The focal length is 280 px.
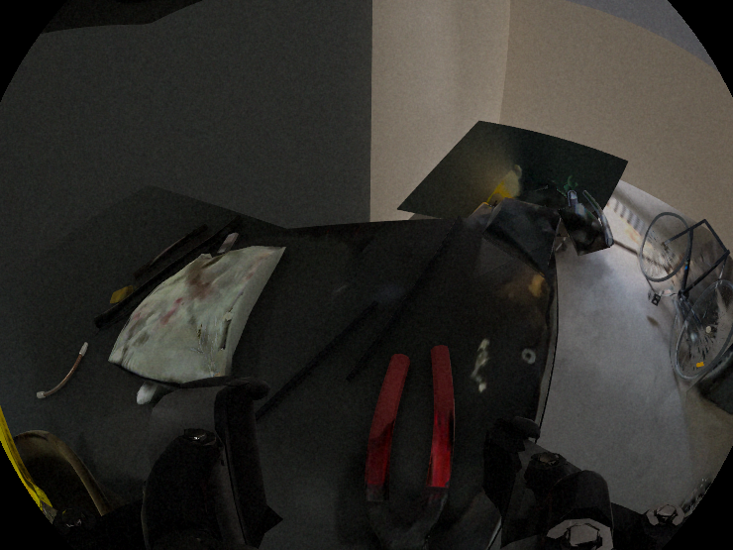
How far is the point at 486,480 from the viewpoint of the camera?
0.215ft

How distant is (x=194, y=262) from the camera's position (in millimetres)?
240

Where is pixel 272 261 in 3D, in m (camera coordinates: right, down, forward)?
(-0.093, -0.014, 0.266)

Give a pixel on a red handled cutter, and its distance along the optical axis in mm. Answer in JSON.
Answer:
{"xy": [394, 518], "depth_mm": 107}

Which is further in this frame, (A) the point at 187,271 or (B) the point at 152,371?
(A) the point at 187,271

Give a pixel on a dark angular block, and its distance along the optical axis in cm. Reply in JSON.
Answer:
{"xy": [520, 231], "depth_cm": 28.7}

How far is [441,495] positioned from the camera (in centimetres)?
11.6

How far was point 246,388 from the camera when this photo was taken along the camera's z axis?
0.069 m

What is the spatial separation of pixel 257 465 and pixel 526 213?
1.121 ft

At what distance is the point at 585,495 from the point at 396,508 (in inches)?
5.31

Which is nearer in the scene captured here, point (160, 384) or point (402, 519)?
point (402, 519)

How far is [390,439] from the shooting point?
146 mm

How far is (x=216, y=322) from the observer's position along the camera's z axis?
184 mm

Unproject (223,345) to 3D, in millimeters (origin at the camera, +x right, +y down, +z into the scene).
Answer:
(-98, 48, 170)

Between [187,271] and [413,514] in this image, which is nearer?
[413,514]

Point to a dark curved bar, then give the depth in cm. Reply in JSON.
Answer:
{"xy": [155, 282], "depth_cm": 24.8}

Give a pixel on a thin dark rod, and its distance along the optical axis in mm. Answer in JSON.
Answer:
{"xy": [274, 397], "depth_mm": 170}

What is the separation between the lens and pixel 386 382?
6.83 inches

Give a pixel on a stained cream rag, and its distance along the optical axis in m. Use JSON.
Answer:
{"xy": [209, 310], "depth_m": 0.193}

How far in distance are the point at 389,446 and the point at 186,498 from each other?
0.474ft

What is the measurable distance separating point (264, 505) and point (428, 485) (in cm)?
9.7

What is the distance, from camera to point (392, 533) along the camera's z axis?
0.330 feet
